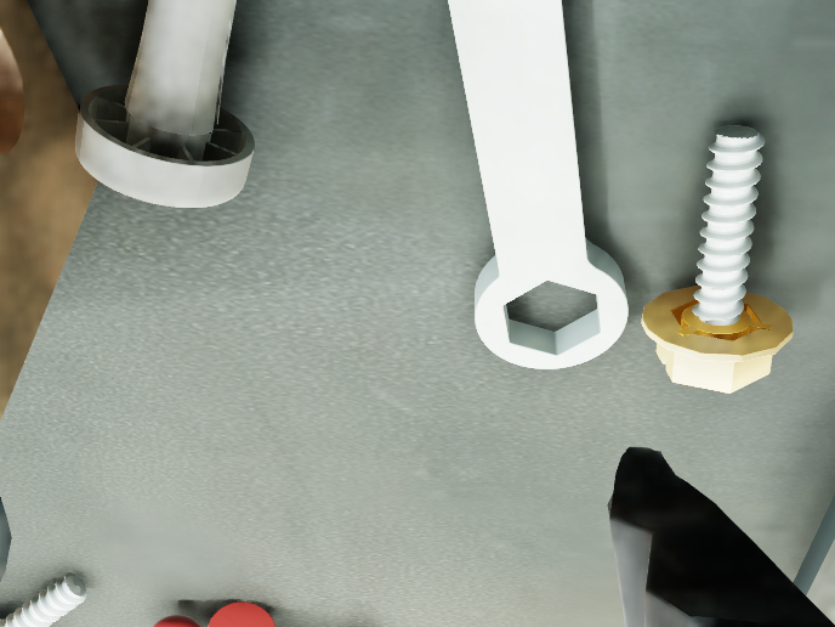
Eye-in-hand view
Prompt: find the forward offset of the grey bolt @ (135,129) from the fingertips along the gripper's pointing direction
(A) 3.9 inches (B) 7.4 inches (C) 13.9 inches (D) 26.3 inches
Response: A

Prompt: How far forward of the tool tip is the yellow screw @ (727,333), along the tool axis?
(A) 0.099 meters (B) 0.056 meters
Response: A

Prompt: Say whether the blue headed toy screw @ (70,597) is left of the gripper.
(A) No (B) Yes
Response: B

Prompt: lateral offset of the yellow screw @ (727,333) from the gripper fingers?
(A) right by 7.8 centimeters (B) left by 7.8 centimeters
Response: A

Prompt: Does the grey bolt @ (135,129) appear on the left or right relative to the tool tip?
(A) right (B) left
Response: B

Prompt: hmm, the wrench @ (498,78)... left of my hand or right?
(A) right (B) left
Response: A

